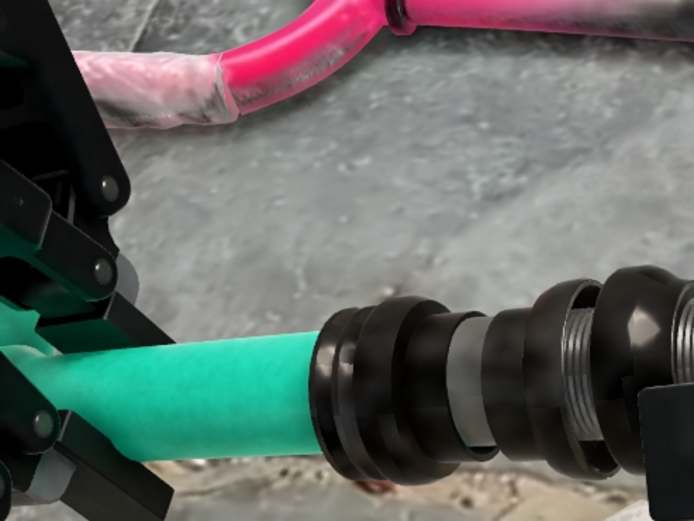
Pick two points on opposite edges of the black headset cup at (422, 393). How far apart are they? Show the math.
Physical size ≈ 3.8 cm
Endpoints: (413, 295), (431, 484)
Apparent size = √((431 − 413)² + (484 − 295)²) = 190 px
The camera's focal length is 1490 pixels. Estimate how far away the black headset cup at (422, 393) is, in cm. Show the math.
Distance from the camera = focal length × physical size / apparent size = 1490 × 3.8 / 190 = 29.8 cm
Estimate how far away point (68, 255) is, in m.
0.32
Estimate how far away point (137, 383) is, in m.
0.32
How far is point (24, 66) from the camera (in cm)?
31.6
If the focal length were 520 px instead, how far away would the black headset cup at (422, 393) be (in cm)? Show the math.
Distance from the camera = focal length × physical size / apparent size = 520 × 3.8 / 190 = 10.4 cm
